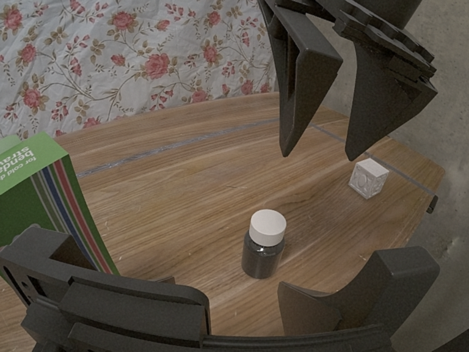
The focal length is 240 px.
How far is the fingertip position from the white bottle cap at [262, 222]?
0.096 m, roughly.
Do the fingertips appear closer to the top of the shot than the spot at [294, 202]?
No.
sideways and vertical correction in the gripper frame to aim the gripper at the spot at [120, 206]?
To line the gripper up with the spot at [120, 206] in its own frame, it should move 0.185 m to the left and 0.060 m down.
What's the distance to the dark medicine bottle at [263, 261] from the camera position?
About 0.244 m.
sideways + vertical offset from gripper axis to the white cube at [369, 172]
To line the gripper up with the white cube at [369, 172] in its own frame, it should move 0.244 m to the right and 0.020 m down.
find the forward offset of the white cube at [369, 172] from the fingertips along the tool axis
0.252 m or so.
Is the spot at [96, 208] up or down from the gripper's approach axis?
In gripper coordinates, the vertical direction toward the spot at [96, 208] is down.
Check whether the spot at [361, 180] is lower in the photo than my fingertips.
No.
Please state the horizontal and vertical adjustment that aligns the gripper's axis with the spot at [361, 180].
The sideways and vertical offset from the gripper's axis to the spot at [361, 180] is 0.238 m to the right and 0.043 m down.
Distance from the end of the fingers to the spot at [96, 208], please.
About 0.296 m straight-line.
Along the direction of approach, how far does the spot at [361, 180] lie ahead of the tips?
Around 0.266 m forward.
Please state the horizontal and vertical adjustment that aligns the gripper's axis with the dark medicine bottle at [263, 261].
Shift 0.035 m to the right and 0.052 m down.
